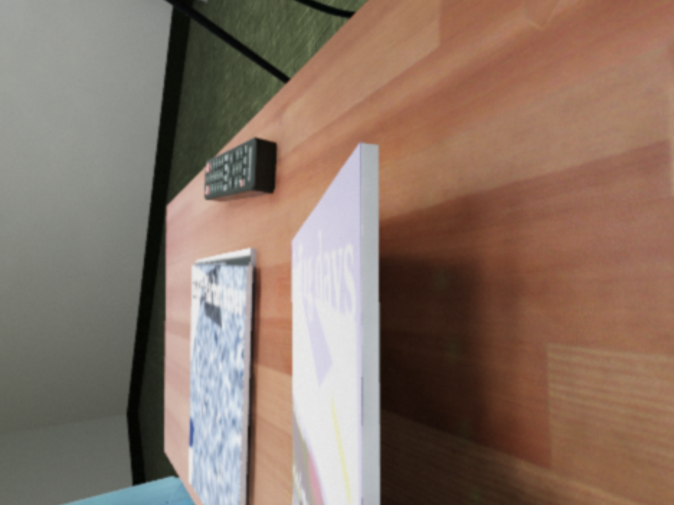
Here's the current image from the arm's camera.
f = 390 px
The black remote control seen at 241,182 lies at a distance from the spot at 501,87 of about 25.4 cm.
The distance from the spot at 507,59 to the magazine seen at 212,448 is 44.8 cm.
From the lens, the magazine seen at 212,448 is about 43.3 cm away.
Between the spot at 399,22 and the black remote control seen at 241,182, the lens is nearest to the spot at 399,22.
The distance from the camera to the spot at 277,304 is 33.3 cm.
